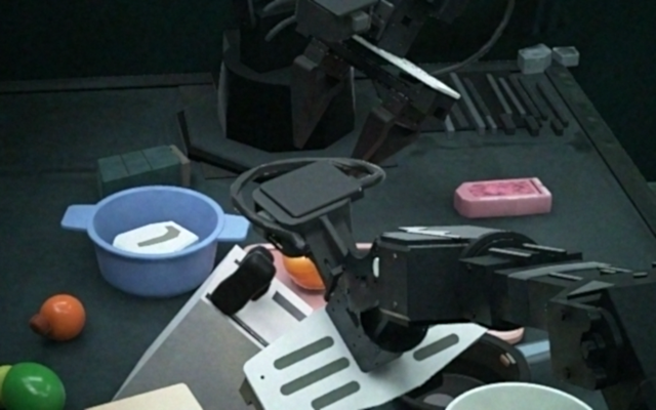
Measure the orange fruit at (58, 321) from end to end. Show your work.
True size ≈ 3.5 cm
Opposite edges: (47, 335), (76, 300)
Size in pixels = √((76 − 47)² + (335 − 300)²) = 45 px
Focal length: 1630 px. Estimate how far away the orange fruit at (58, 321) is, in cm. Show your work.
Depth = focal length × true size / size in pixels = 1630 × 3.5 / 45 = 126.8 cm
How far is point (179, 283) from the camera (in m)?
1.32
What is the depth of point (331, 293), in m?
0.93
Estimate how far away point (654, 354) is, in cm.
51.9
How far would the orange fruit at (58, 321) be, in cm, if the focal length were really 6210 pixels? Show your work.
Depth = focal length × true size / size in pixels = 6210 × 3.5 / 45 = 483.0 cm
